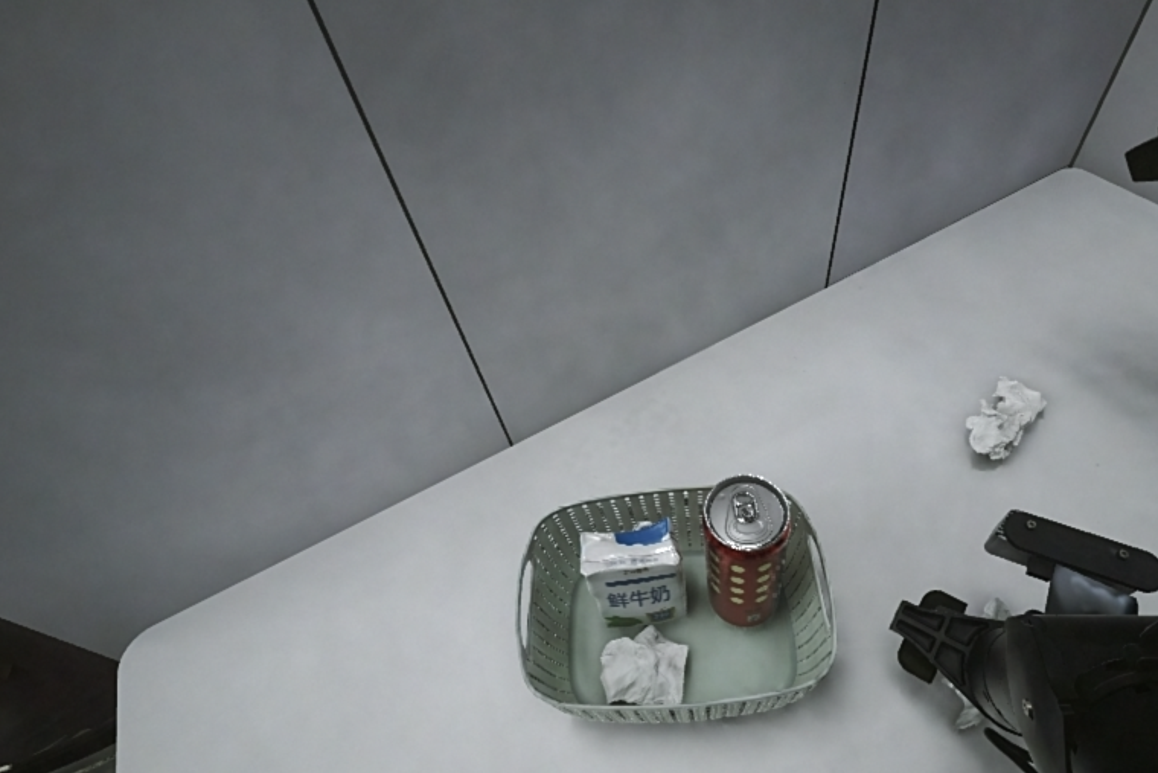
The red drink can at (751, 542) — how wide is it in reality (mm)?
54
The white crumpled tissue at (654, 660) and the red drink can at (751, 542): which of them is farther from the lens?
white crumpled tissue
